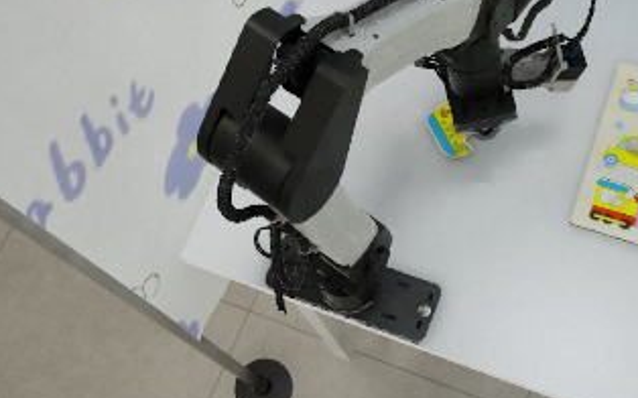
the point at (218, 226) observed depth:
40.4 in.
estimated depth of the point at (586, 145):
38.7 in.
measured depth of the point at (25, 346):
71.9 in.
